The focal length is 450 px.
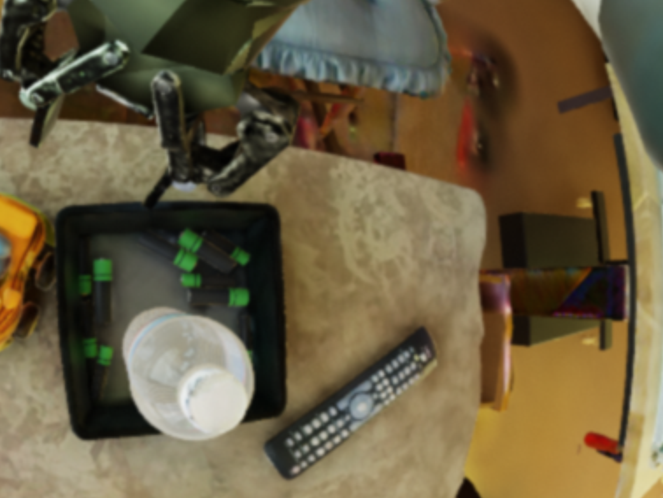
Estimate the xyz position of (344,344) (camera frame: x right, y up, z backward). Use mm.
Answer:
(13, -92, -427)

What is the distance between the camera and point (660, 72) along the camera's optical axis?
7.5 centimetres

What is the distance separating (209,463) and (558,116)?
1829 mm

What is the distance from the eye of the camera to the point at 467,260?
51.5 centimetres

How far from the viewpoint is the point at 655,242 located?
48.3 centimetres

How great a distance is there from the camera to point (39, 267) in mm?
279

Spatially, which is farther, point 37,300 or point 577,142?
point 577,142

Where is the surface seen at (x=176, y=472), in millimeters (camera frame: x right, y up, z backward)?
(-133, -194, -338)

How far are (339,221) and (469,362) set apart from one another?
0.24 m

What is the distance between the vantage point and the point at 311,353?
0.41 meters

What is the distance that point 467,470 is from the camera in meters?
1.28

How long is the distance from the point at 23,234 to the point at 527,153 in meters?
1.59

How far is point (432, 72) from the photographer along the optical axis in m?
0.68

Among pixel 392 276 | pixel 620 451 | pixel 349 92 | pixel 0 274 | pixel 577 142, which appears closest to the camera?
pixel 0 274

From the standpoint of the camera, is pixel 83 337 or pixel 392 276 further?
pixel 392 276

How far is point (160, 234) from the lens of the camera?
0.34 m

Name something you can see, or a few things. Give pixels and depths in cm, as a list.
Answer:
- clear water bottle (167, 341): 19.2 cm
- black remote (353, 407): 39.9 cm

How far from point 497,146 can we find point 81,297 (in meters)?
1.40
